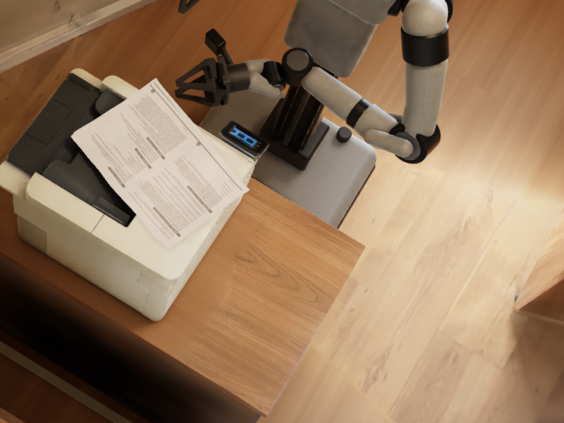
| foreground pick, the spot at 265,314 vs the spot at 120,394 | The spot at 265,314. |
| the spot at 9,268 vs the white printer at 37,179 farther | The spot at 9,268. |
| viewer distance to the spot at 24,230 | 2.6 m. |
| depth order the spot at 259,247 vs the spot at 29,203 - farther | The spot at 259,247. |
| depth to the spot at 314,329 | 2.7 m. |
